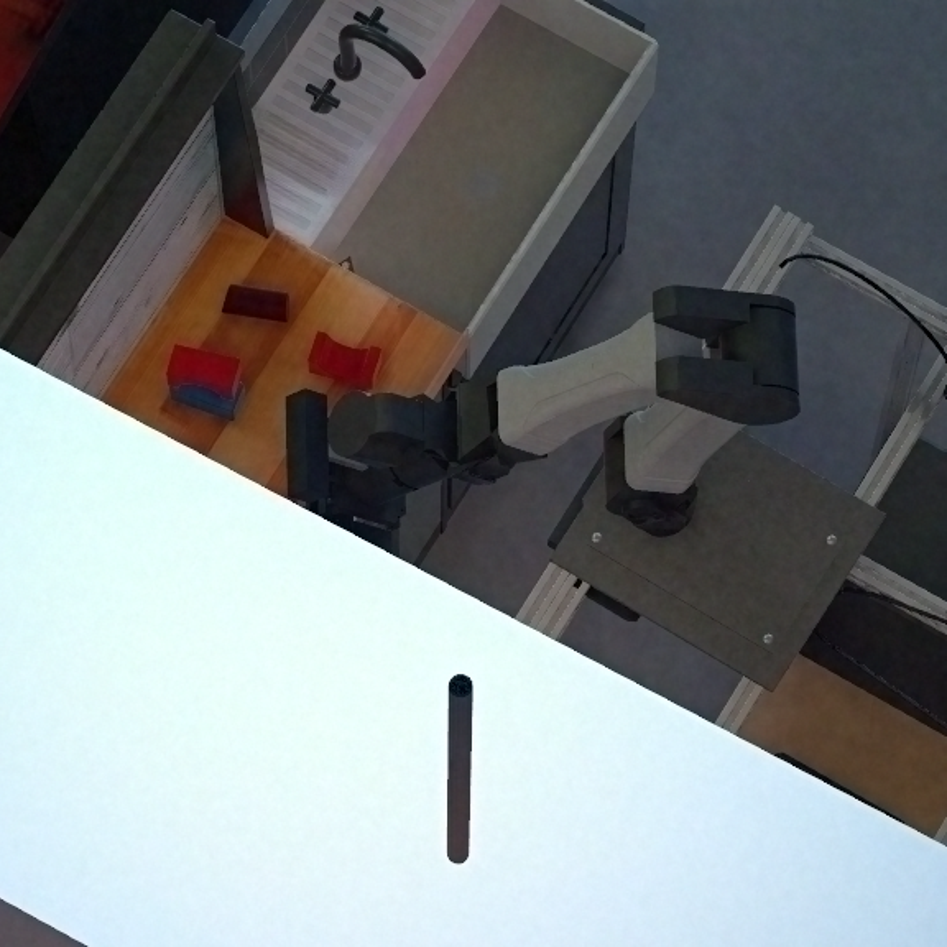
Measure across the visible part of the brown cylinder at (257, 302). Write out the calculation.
Real size ≈ 5.8 cm
Edge pixels: (225, 298), (289, 307)
Size in pixels = √((289 − 225)² + (307 − 298)²) = 65 px
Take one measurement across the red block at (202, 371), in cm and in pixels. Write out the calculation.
Real size ≈ 6.2 cm
Edge pixels: (169, 364), (238, 380)
Size in pixels = √((238 − 169)² + (380 − 364)²) = 71 px
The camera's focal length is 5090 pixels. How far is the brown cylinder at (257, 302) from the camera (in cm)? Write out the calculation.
Distance from the camera = focal length × real size ÷ size in pixels = 5090 × 5.8 ÷ 65 = 454.2 cm
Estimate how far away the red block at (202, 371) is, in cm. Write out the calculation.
Distance from the camera = focal length × real size ÷ size in pixels = 5090 × 6.2 ÷ 71 = 444.5 cm
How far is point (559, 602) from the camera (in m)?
4.399
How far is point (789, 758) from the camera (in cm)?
475.7
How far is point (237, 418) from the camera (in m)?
4.530
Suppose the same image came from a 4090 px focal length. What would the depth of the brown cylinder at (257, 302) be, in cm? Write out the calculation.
Distance from the camera = focal length × real size ÷ size in pixels = 4090 × 5.8 ÷ 65 = 365.0 cm
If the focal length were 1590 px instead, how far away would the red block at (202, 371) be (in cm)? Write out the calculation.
Distance from the camera = focal length × real size ÷ size in pixels = 1590 × 6.2 ÷ 71 = 138.8 cm
